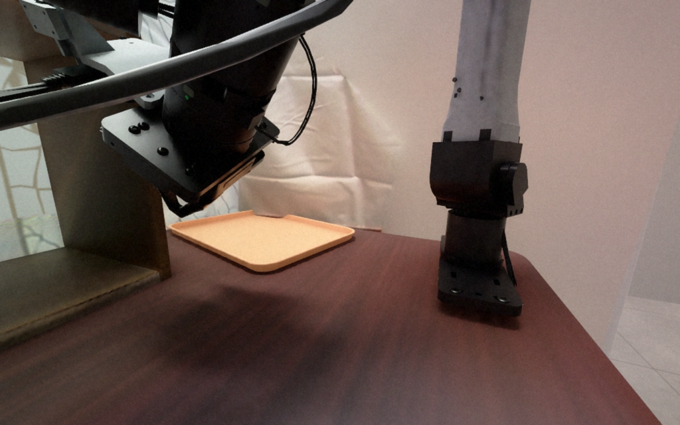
From this vantage point, how far off is the orange tray located at column 236, row 238 in cm?
=> 44.9
Need the farther of the spot at column 467, row 293 and the spot at column 161, row 102 from the camera.
=> spot at column 467, row 293
depth from camera for the spot at column 466, row 135
Measure in cm.
=> 26.1
